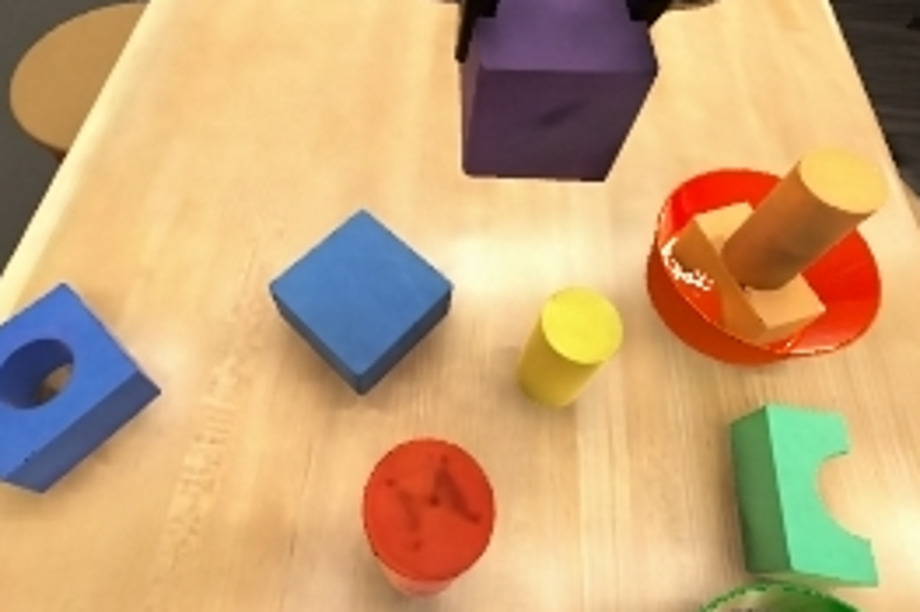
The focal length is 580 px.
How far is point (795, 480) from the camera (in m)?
0.27
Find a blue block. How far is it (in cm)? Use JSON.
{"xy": [15, 435], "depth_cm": 28.2}
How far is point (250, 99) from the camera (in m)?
0.45
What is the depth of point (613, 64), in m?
0.12
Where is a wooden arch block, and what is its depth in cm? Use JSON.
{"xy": [704, 250], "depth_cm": 34.4}
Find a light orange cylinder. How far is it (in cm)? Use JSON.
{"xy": [813, 225], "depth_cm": 27.0}
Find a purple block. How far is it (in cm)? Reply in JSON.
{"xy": [540, 78], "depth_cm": 12.4}
